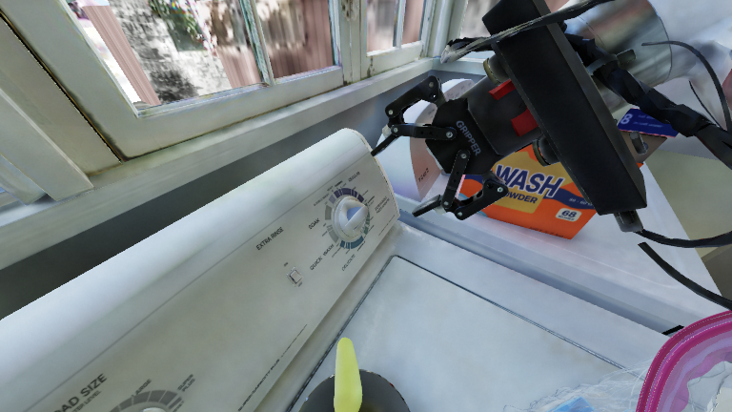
Q: Tell me the distance from the viewpoint to the point at column 506, row 24. Answer in a sentence.
A: The distance from the camera to the point at column 506, row 24 comes out to 11.4 cm.
Q: Depth estimate for the long yellow-green utensil at column 348, row 362, please. Answer in a sentence.
A: The distance from the camera to the long yellow-green utensil at column 348, row 362 comes out to 24.1 cm.
Q: Could you estimate how far the point at column 537, row 62 is from the camera? Answer in a sentence.
A: Relative to the camera, the point at column 537, row 62 sits at a depth of 11.5 cm.
Q: What is the depth value of the point at column 378, row 150? Answer in a sentence.
A: Looking through the camera, the point at column 378, row 150 is about 26.5 cm away.
Q: What's nearer the camera in this picture, the point at column 452, row 298 or the point at column 606, row 121? Answer in a sentence.
A: In the comparison between the point at column 452, row 298 and the point at column 606, row 121, the closer to the camera is the point at column 606, row 121.
Q: I need to know which is nearer the camera, the point at column 86, row 257 or the point at column 538, row 194. Answer in a sentence.
A: Looking at the point at column 86, row 257 and the point at column 538, row 194, the camera sits closer to the point at column 86, row 257.
Q: Using depth, how far is the long yellow-green utensil at column 348, row 362 from the point at column 537, row 62? Answer in a sentence.
A: The distance separating the long yellow-green utensil at column 348, row 362 and the point at column 537, row 62 is roughly 29.5 cm.
